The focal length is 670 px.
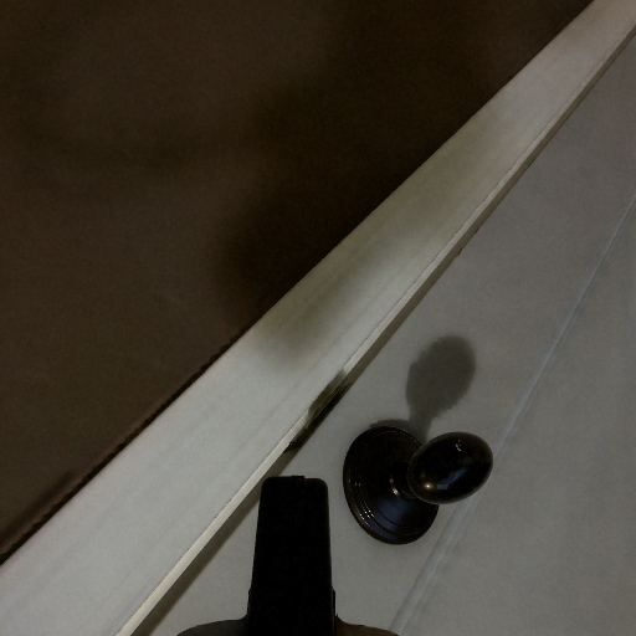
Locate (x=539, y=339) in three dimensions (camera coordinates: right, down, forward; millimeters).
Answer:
(173, 17, 522)

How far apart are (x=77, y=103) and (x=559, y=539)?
1.386 ft

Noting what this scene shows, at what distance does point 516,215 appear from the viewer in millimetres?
564

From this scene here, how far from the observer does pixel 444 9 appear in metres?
0.614

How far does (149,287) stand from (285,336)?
0.080m

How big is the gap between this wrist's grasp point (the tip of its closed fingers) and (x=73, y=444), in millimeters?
218

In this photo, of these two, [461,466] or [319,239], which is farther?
[319,239]

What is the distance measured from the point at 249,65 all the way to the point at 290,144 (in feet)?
0.204

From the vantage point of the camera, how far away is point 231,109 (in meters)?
0.430

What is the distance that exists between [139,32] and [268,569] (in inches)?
15.51

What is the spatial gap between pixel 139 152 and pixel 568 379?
1.223ft

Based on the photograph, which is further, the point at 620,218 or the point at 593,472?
the point at 620,218

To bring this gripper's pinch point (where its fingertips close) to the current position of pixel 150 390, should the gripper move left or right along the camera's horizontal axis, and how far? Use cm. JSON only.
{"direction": "left", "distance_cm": 8.0}

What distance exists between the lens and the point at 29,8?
37.5 centimetres

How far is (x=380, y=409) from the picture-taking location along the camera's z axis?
0.413 meters

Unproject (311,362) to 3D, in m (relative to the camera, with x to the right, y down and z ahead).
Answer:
(-0.004, 0.026, 0.389)

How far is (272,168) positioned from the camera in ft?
1.416

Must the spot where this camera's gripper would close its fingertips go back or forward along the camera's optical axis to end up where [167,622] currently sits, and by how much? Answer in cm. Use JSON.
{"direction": "forward", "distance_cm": 18.4}

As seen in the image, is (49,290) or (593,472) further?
(593,472)

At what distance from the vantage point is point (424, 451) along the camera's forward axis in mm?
344

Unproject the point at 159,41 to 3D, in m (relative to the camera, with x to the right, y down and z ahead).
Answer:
(-0.099, -0.173, 0.418)

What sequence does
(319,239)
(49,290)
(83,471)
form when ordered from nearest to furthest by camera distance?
(83,471) → (49,290) → (319,239)

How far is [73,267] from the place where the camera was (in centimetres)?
33.6

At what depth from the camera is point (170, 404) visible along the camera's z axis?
33.0cm

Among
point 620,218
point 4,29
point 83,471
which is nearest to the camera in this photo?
point 83,471

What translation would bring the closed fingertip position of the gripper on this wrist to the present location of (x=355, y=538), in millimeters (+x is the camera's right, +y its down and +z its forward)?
(25, 88, 252)

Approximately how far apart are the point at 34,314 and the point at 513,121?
455 millimetres
